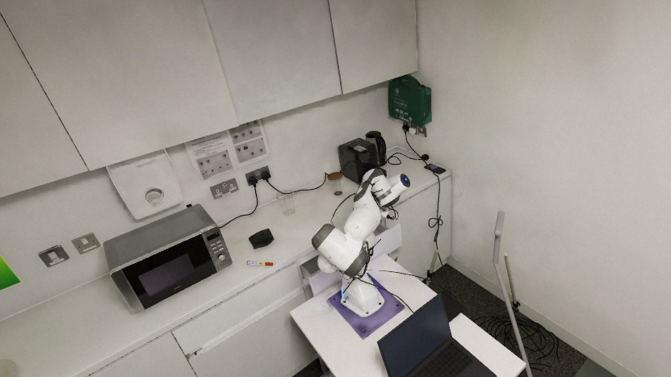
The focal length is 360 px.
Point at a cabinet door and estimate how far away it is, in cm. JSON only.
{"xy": [275, 12], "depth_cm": 166.0}
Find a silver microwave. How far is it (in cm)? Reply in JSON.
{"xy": [195, 237], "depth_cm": 162.3}
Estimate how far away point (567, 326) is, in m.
2.189
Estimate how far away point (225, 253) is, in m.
1.747
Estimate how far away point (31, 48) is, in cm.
119.5
